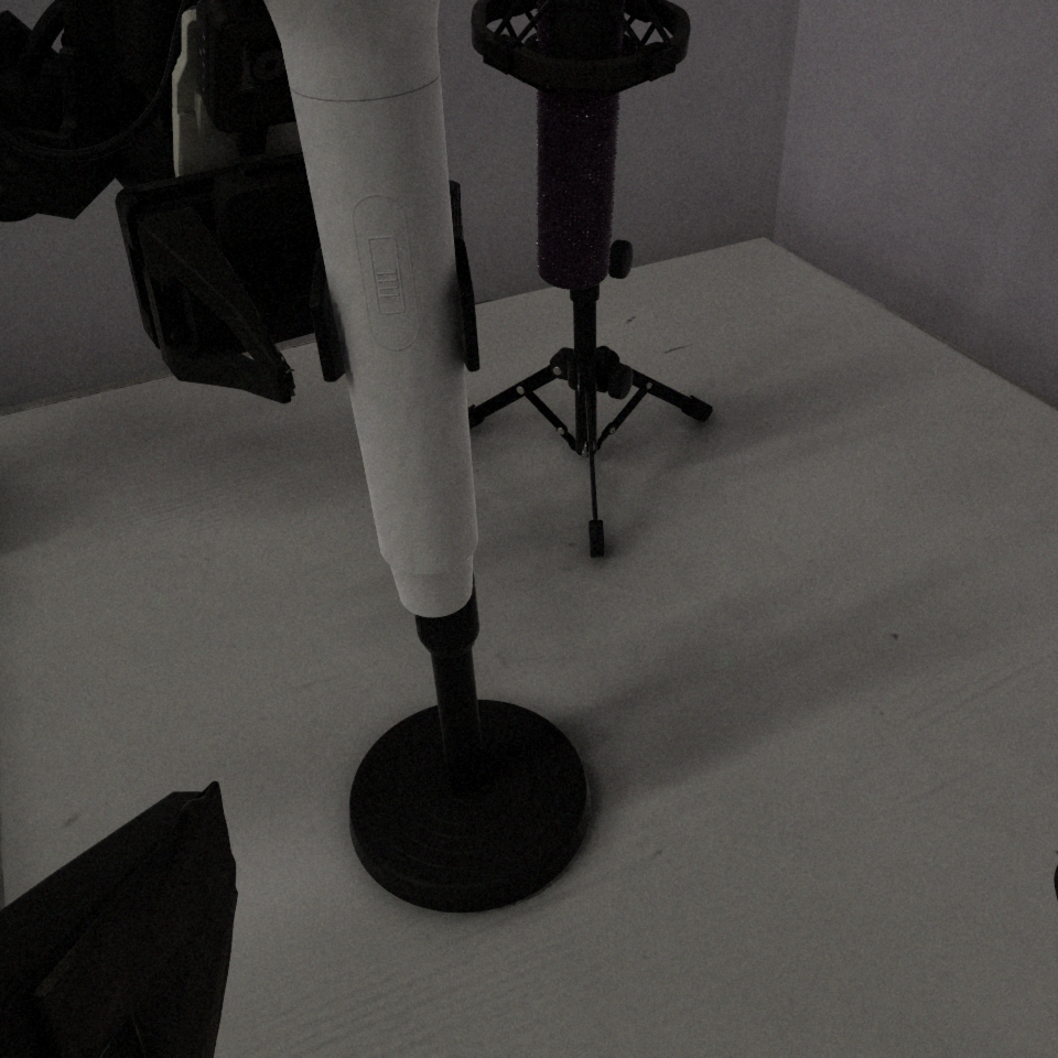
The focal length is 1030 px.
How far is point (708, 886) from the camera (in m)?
0.443
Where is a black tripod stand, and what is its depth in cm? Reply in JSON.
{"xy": [573, 32], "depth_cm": 43.2}
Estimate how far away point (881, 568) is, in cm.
60.2
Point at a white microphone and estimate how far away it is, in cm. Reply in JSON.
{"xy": [379, 283], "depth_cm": 25.3}
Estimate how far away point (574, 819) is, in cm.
45.4
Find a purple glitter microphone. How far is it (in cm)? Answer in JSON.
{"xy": [582, 114], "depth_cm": 46.3}
